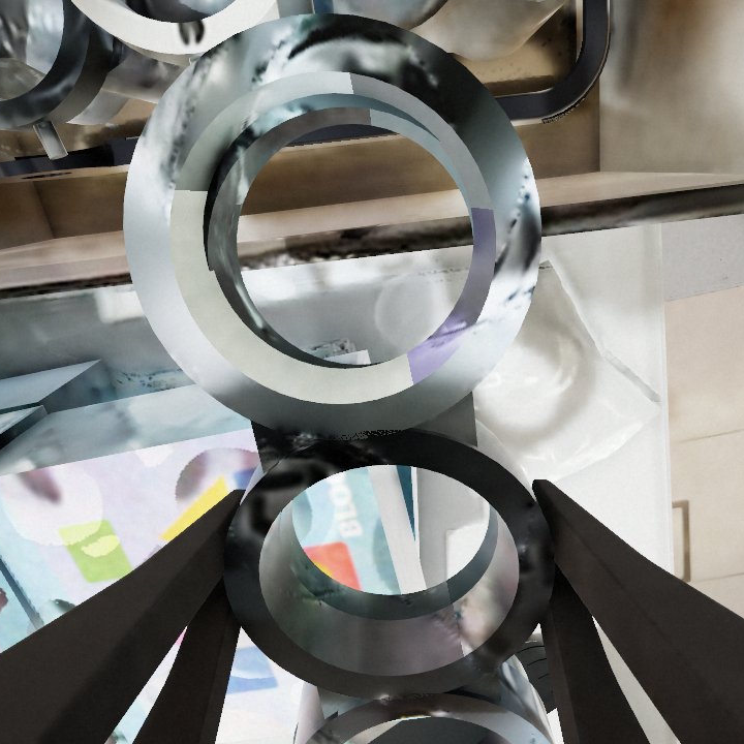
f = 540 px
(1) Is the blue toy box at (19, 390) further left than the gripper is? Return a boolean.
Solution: true
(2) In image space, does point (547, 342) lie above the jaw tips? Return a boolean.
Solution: True.
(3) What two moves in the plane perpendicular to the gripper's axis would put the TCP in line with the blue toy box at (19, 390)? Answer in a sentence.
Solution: In the tool frame, pointing the fingers straight at the blue toy box at (19, 390) calls for a shift of 6.9 inches to the left and 2.1 inches down.
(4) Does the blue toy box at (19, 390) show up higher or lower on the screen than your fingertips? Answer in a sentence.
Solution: In the shot, the blue toy box at (19, 390) appears higher than the fingertips.
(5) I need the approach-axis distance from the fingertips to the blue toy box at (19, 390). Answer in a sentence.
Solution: The approach-axis offset between the TCP and the blue toy box at (19, 390) is 5.1 inches.
